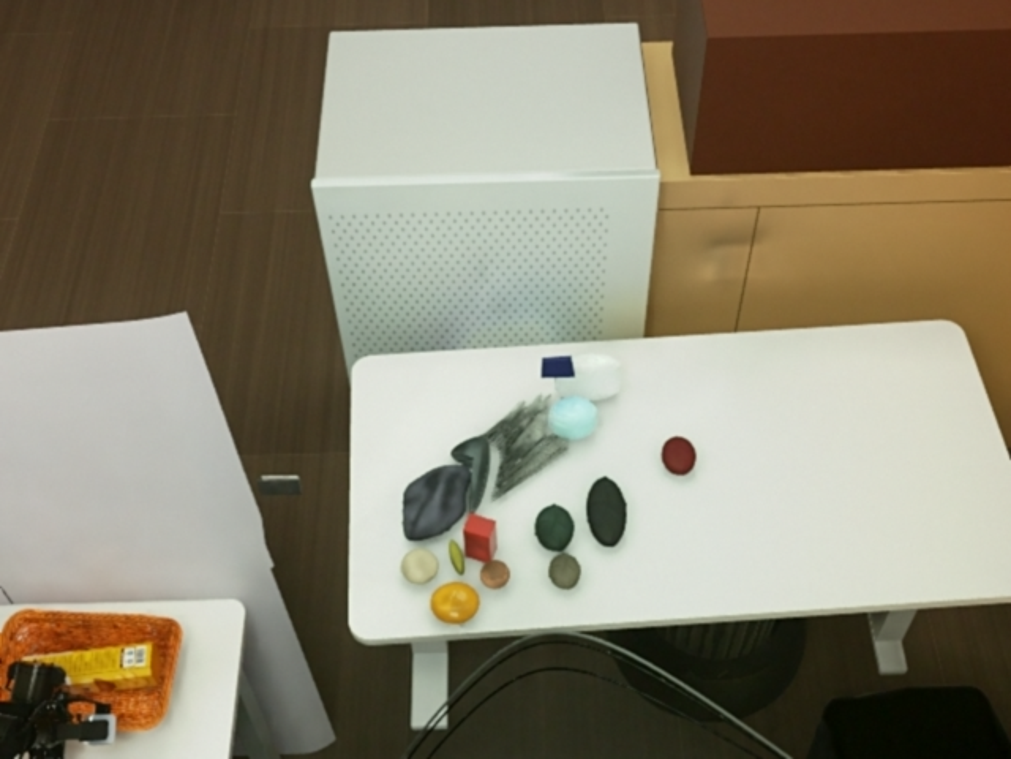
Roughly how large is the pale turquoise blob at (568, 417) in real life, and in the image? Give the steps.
True size ≈ 8.8 cm
Edges: (548, 417), (596, 417)
Apparent size = 596 - 548 = 48 px
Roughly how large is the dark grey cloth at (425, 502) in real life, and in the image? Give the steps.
True size ≈ 11.1 cm
Edges: (403, 502), (466, 502)
Apparent size = 466 - 403 = 63 px
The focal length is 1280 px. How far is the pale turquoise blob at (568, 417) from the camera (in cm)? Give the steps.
Distance from the camera = focal length × true size / apparent size = 1280 × 8.8 / 48 = 234.7 cm
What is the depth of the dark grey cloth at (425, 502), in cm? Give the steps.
Distance from the camera = focal length × true size / apparent size = 1280 × 11.1 / 63 = 225.5 cm
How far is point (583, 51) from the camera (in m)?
2.548
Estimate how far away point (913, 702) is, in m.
2.518
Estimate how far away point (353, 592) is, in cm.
219.6
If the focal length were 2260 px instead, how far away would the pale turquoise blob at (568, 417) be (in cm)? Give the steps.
Distance from the camera = focal length × true size / apparent size = 2260 × 8.8 / 48 = 414.3 cm
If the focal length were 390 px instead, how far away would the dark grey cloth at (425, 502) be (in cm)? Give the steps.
Distance from the camera = focal length × true size / apparent size = 390 × 11.1 / 63 = 68.7 cm
